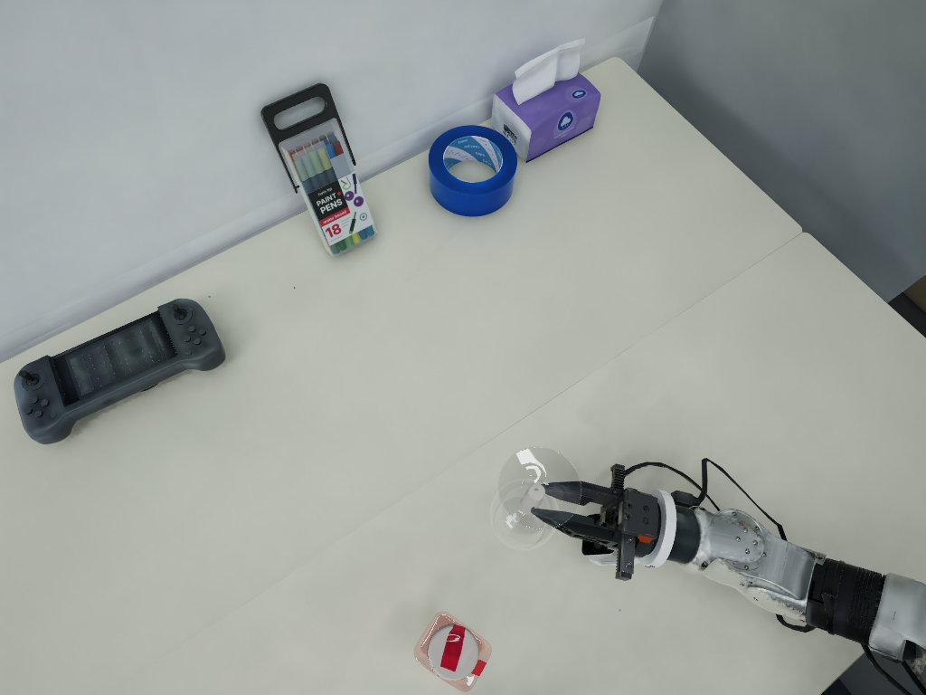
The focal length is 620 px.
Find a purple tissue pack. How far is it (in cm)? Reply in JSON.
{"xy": [539, 89], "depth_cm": 85.0}
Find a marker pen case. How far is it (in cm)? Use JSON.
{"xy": [340, 183], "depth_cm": 74.9}
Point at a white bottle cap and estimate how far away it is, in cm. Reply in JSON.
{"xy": [444, 655], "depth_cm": 47.8}
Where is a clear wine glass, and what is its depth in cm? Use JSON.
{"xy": [523, 501], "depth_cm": 51.2}
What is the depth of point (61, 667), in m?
0.61
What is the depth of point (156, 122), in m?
0.62
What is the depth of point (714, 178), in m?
0.89
